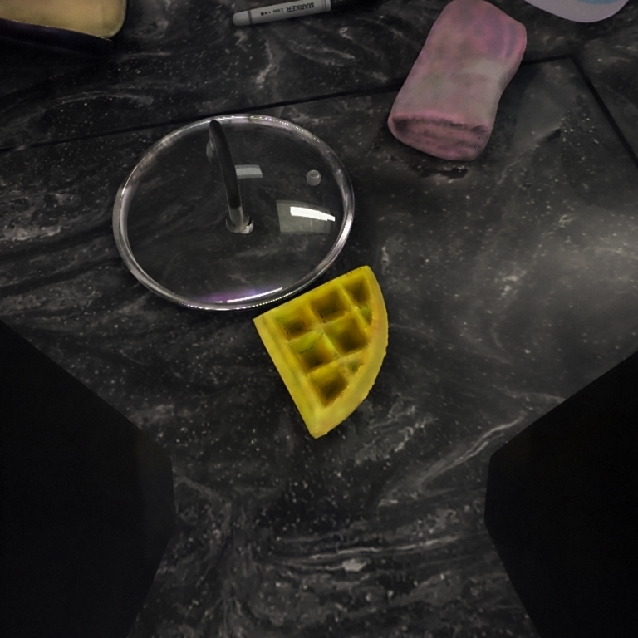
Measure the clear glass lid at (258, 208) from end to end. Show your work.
Physical size ~ 16.8 cm
Edges: (113, 233), (353, 193)
Size in the image = sqrt((353 - 113)**2 + (233 - 193)**2) = 243 px
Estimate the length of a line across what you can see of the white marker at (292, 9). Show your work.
Physical size ~ 8.6 cm
Edges: (233, 19), (330, 3)
Size in the image = sqrt((330 - 233)**2 + (19 - 3)**2) = 98 px
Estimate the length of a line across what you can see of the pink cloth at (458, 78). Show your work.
Physical size ~ 7.4 cm
Edges: (416, 60), (500, 96)
Size in the image = sqrt((500 - 416)**2 + (96 - 60)**2) = 91 px
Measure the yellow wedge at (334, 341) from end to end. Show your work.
Physical size ~ 7.1 cm
Edges: (309, 290), (363, 399)
Size in the image = sqrt((363 - 309)**2 + (399 - 290)**2) = 122 px
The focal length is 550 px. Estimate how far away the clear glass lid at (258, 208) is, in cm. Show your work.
Distance = focal length * physical size / size in the image = 550 * 16.8 / 243 = 38.0 cm
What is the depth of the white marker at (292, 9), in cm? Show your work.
Distance = focal length * physical size / size in the image = 550 * 8.6 / 98 = 48.3 cm
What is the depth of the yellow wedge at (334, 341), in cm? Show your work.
Distance = focal length * physical size / size in the image = 550 * 7.1 / 122 = 32.0 cm
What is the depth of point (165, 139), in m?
0.414
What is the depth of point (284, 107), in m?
0.441
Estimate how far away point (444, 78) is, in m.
0.411
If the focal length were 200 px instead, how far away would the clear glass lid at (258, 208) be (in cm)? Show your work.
Distance = focal length * physical size / size in the image = 200 * 16.8 / 243 = 13.8 cm
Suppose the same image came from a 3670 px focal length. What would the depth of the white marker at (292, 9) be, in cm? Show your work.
Distance = focal length * physical size / size in the image = 3670 * 8.6 / 98 = 322.1 cm
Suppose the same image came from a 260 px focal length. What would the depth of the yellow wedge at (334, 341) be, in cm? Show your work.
Distance = focal length * physical size / size in the image = 260 * 7.1 / 122 = 15.1 cm
